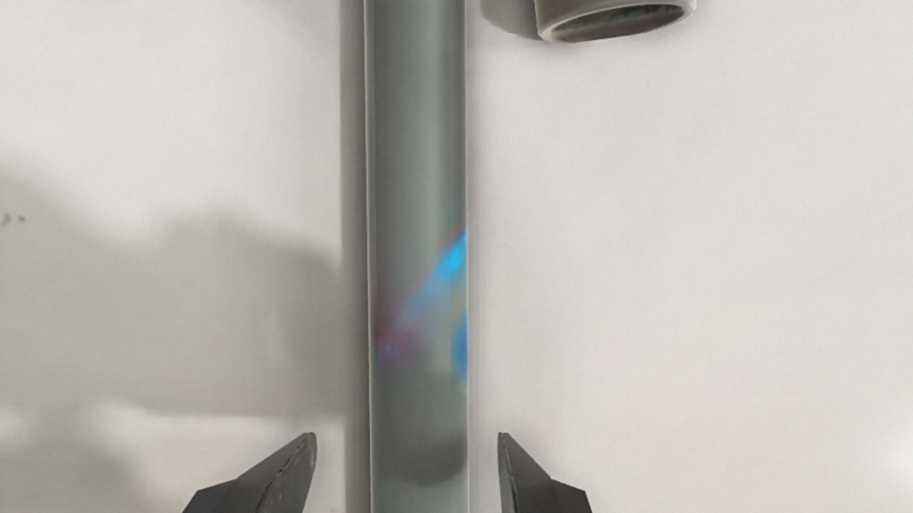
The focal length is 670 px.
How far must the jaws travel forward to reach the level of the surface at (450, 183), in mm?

5 mm

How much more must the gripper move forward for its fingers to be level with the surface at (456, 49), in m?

0.01 m

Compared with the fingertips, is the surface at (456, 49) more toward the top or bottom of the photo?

top

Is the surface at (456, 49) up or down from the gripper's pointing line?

up

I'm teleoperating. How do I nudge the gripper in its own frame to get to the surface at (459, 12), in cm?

right: 1 cm, up: 9 cm, forward: 1 cm

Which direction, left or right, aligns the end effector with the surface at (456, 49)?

right

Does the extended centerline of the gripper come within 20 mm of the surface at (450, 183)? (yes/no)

no

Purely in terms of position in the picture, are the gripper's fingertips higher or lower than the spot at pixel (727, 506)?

higher

